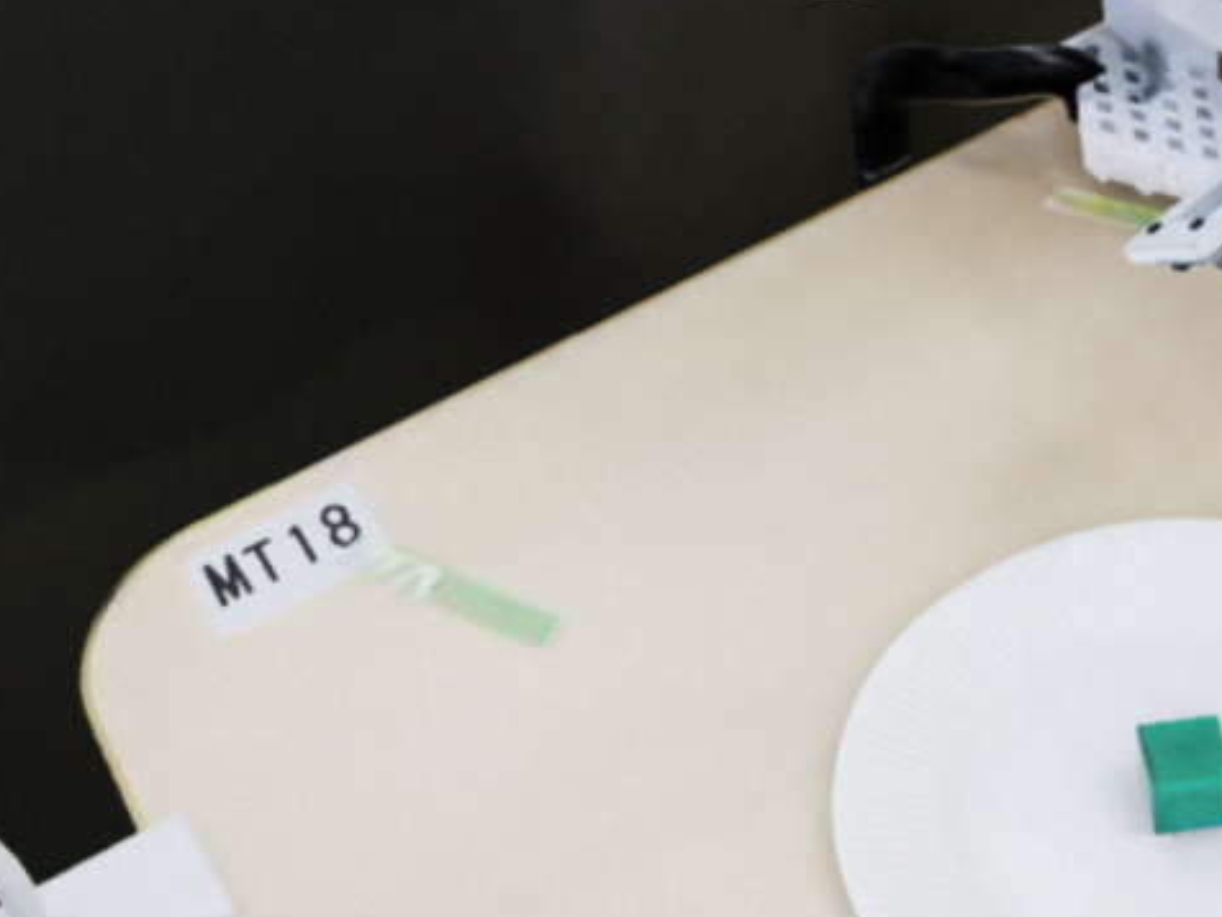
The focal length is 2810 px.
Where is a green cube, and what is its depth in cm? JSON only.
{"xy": [1179, 777], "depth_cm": 69.6}
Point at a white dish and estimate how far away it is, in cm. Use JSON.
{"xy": [1038, 702], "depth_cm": 74.8}
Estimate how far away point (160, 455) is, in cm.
137.7
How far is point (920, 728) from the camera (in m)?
0.744
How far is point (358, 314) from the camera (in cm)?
137.8
